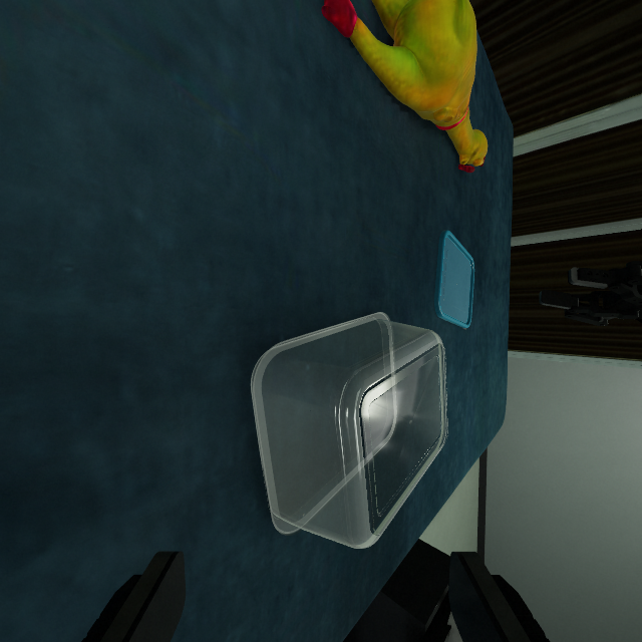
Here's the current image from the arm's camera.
- jaw tip to the teal lid @ (452, 293) distance: 35.5 centimetres
- Up/down (gripper camera) from the tool axis to the yellow rubber chicken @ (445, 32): up
- the clear plastic container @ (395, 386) from gripper fingertips: 8.1 centimetres
